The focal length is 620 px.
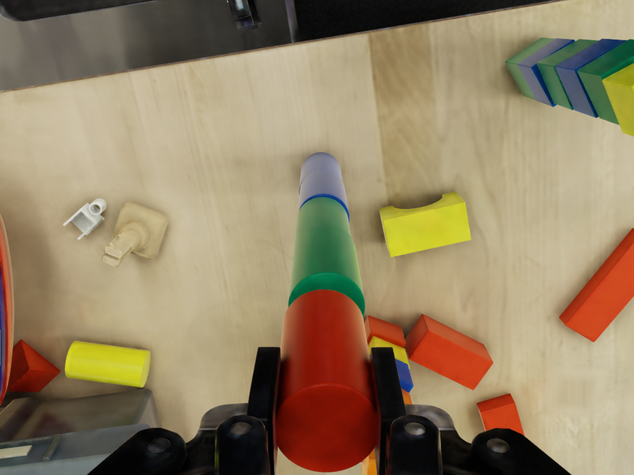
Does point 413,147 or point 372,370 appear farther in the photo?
point 413,147

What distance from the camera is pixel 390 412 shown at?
15.8cm

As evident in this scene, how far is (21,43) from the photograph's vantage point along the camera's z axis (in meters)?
1.27

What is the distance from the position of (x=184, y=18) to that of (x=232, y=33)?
0.10 metres

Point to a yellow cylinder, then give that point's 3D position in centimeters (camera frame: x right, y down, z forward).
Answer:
(118,367), at (-15.5, 10.1, 48.6)

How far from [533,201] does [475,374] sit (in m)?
0.14

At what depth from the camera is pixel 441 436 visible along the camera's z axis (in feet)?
0.51

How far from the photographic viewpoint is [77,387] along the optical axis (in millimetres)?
525

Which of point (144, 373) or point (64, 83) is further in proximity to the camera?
point (144, 373)

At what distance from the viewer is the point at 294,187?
46.7cm

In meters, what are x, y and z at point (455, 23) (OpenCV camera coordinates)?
(0.096, -0.147, 0.429)

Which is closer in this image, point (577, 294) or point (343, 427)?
point (343, 427)

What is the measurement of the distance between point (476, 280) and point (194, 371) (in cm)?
24.3

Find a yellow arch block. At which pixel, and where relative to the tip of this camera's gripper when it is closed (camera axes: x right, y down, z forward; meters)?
(413,237), offset (0.067, -0.043, 0.253)

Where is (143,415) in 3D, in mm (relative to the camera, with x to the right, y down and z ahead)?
(-136, 140, 488)

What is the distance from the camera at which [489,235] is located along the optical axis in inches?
18.92

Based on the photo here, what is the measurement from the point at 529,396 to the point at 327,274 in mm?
366

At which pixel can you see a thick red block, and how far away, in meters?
(433, 347), 0.479 meters

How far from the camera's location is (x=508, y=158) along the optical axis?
460mm

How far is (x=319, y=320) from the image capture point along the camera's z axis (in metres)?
0.20
